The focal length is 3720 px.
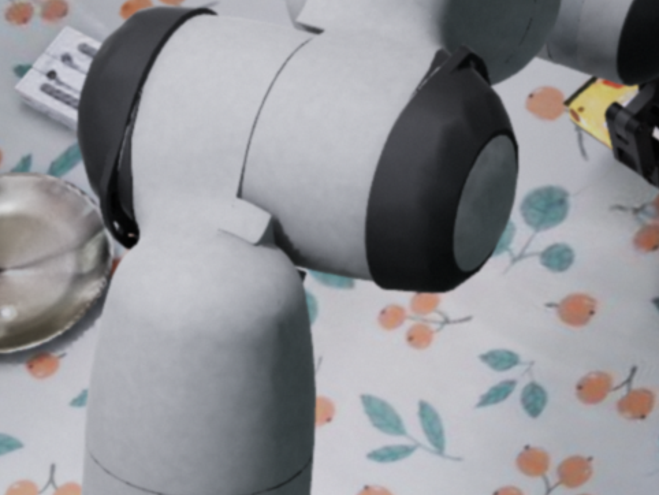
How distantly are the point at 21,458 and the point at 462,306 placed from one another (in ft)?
0.99

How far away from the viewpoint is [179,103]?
5.761 feet

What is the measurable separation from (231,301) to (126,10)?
908 millimetres

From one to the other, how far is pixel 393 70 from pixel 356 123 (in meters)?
0.04

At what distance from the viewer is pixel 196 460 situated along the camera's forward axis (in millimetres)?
1724

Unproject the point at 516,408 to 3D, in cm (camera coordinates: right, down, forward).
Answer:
(11.9, 10.2, 236.5)

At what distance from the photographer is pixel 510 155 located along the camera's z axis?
1.75 meters

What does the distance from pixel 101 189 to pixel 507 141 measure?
19.4 centimetres

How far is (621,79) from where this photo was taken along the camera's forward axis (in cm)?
210.8

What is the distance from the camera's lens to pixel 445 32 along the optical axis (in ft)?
5.89

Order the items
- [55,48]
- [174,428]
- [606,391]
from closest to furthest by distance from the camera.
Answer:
[174,428] < [606,391] < [55,48]

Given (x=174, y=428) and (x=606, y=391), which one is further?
(x=606, y=391)

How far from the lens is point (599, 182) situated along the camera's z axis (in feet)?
8.05

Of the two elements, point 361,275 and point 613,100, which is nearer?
point 361,275

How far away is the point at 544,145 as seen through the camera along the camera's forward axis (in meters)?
2.48

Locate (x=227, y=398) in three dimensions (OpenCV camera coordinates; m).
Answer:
(-0.047, 0.070, 1.713)

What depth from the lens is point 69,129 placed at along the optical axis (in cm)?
253.6
